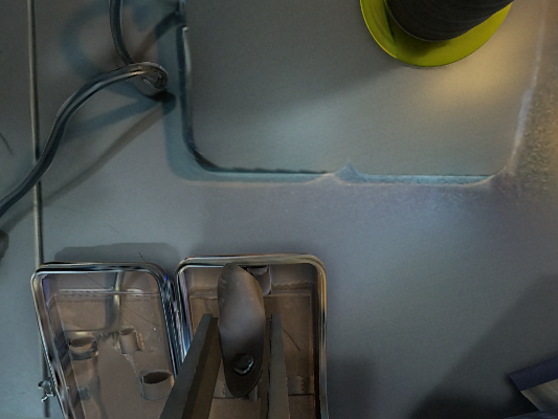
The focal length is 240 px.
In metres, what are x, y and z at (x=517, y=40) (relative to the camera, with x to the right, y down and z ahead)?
(0.118, -0.084, 0.120)

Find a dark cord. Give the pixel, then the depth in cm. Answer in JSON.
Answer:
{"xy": [47, 161], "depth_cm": 12.0}

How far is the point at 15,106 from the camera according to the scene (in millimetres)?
132

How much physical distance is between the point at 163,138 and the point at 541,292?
0.775 feet

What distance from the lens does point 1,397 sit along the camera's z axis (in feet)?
0.550

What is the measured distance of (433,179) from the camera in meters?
0.133

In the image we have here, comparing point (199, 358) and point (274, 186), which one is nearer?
point (199, 358)

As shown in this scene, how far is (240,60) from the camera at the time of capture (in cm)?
12.5

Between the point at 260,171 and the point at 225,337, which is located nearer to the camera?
the point at 225,337

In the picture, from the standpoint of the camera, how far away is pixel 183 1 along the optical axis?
0.121m

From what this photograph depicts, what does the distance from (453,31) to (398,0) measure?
28 mm

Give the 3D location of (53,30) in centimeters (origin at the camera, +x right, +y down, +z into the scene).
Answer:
(-11.7, -9.2, 12.5)

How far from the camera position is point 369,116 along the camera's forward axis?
0.128 m

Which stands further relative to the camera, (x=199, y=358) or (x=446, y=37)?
(x=446, y=37)

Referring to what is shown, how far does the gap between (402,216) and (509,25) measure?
0.105 m

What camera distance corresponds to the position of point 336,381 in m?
0.158

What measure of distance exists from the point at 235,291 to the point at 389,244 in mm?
92

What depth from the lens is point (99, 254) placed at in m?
0.146
